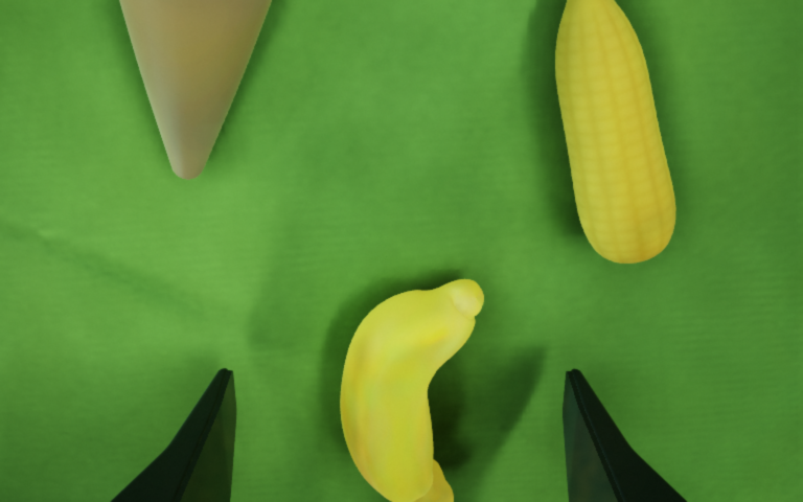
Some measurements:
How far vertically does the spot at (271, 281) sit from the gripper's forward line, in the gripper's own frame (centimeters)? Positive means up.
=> 2.3
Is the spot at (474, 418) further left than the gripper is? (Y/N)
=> N
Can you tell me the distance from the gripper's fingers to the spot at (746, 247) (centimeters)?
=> 8.0
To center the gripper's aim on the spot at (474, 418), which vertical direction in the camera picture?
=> down
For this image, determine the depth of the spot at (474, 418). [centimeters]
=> 21.2
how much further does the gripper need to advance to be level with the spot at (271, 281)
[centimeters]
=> 0.7
